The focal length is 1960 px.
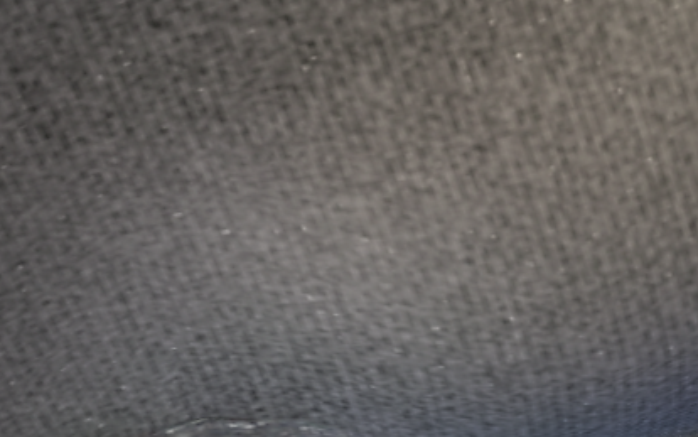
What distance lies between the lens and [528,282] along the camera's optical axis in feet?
2.54

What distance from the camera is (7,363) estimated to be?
31.92 inches

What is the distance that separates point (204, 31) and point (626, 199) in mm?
177

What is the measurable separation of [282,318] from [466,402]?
8.7 cm

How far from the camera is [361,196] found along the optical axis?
760 mm

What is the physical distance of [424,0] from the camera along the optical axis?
719 millimetres

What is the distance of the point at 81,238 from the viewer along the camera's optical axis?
0.77m

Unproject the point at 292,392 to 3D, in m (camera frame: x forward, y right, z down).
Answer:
(0.852, -0.024, 0.075)

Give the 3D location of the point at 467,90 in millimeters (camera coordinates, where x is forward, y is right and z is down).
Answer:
(737, 45, -48)

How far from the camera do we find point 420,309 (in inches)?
31.04

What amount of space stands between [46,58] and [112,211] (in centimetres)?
8.3

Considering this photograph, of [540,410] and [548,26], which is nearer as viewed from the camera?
[548,26]

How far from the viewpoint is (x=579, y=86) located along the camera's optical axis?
74.0 cm

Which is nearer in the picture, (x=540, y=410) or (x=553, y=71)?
(x=553, y=71)

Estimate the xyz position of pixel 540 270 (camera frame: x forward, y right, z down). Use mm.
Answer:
(770, 75, 21)

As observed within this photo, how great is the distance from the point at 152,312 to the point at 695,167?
0.23m

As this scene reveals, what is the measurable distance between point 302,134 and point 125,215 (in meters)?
0.08

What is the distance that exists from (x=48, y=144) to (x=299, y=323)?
0.14 m

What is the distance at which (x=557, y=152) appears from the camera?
29.47 inches

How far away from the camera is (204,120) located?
740 millimetres
